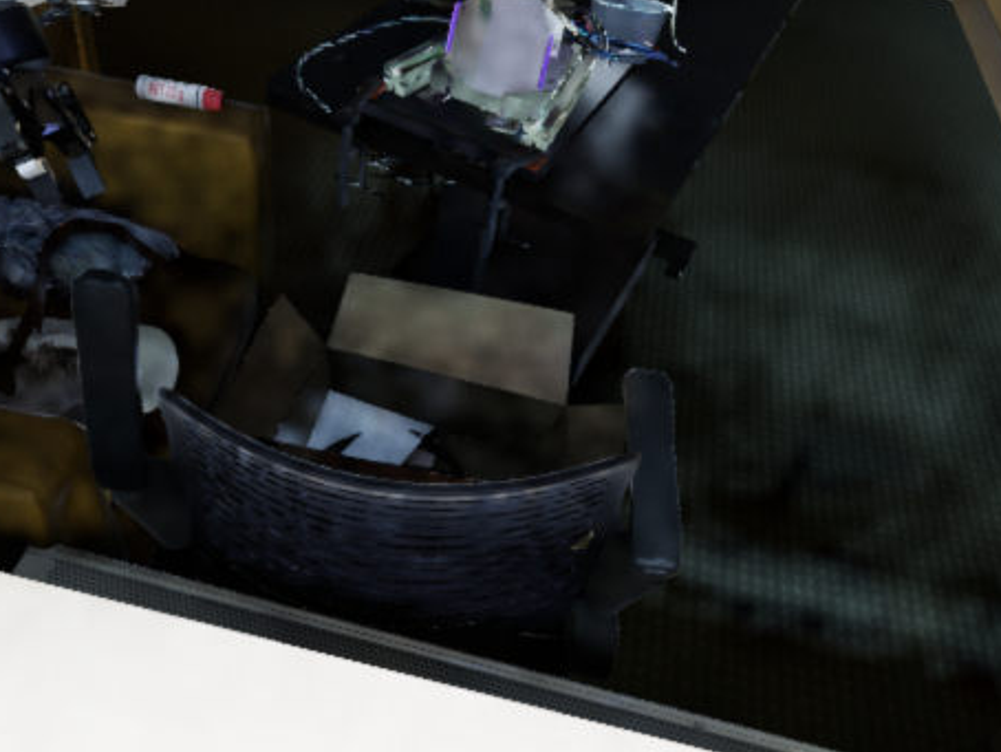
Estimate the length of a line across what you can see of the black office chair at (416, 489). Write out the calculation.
Real size ≈ 58.2 cm
Endpoints: (86, 428), (680, 538)
Size in the image = √((680 - 86)² + (538 - 428)²) = 604 px
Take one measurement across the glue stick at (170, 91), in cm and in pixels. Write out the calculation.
Real size ≈ 13.1 cm
Endpoints: (136, 85), (224, 101)
Size in the image = √((224 - 136)² + (101 - 85)²) = 89 px
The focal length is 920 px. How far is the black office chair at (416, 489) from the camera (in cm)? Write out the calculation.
Depth = focal length · real size / size in the image = 920 · 58.2 / 604 = 88.6 cm
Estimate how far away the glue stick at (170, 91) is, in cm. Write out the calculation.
Depth = focal length · real size / size in the image = 920 · 13.1 / 89 = 135.4 cm
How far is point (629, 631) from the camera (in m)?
1.619
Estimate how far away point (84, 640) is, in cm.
69.8
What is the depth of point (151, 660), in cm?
69.3
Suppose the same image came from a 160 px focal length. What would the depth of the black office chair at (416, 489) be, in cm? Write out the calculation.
Depth = focal length · real size / size in the image = 160 · 58.2 / 604 = 15.4 cm
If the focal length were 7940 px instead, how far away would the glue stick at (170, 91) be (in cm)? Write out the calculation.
Depth = focal length · real size / size in the image = 7940 · 13.1 / 89 = 1168.7 cm
